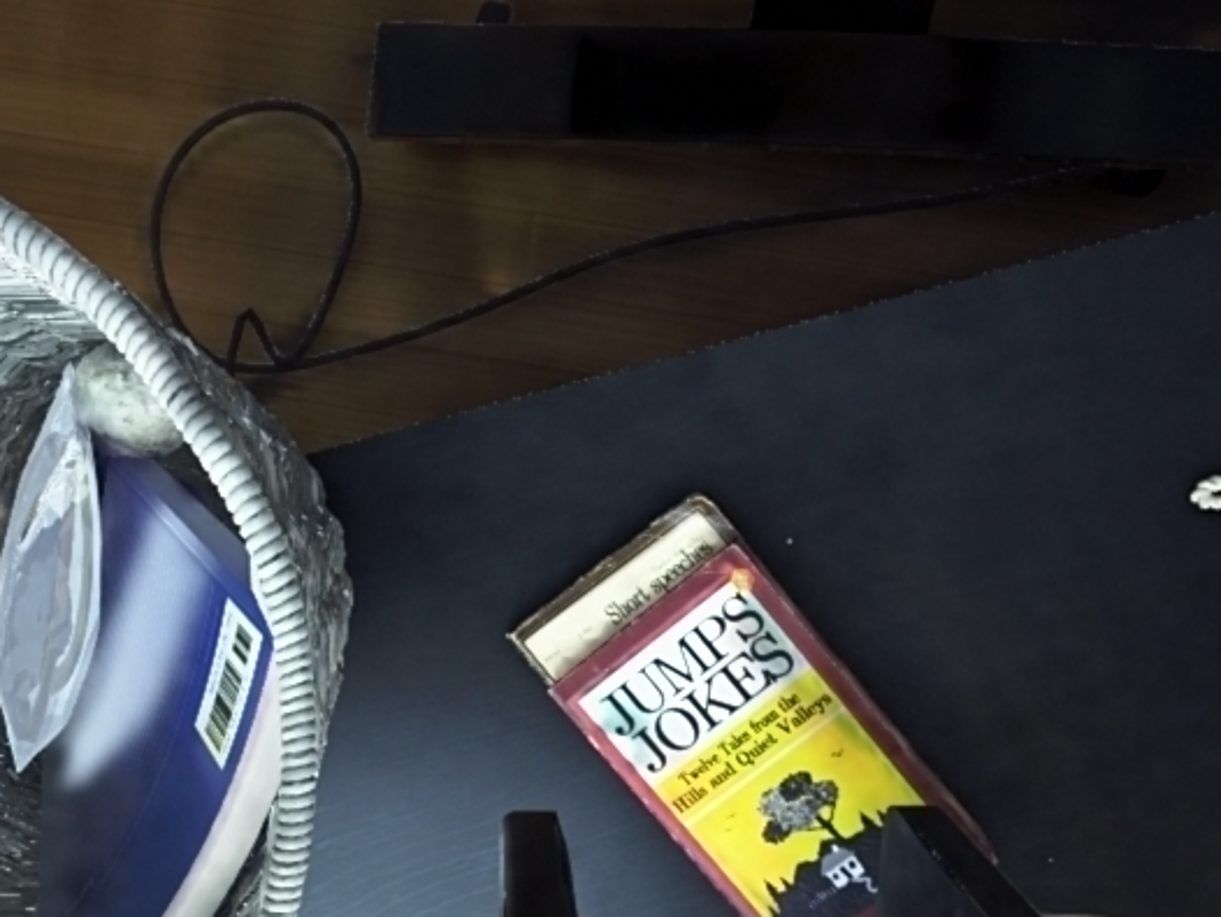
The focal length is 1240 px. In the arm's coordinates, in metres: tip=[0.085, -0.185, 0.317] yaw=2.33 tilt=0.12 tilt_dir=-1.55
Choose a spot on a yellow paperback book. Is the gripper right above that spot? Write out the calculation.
Yellow paperback book: at (734, 767)
Where the gripper would land: (624, 556)
Error right in the picture ~ 0.048 m
Error up in the picture ~ -0.090 m
Picture right, in the arm's axes = (cos(yaw), sin(yaw)) = (cos(2.33), sin(2.33)) = (-0.688, 0.725)
Picture up, in the arm's axes = (-sin(yaw), cos(yaw)) = (-0.725, -0.688)
Move = error right * picture right + error up * picture up = 0.048 * (-0.688, 0.725) + (-0.090) * (-0.725, -0.688) = (0.032, 0.097) m
Goal = tip + move = (0.085, -0.185) + (0.032, 0.097) = (0.117, -0.088) m
Length of the move = sqrt(0.032**2 + 0.097**2) = 0.102 m
Lined up (within 0.02 m)? 0.102 >= 0.02, so no
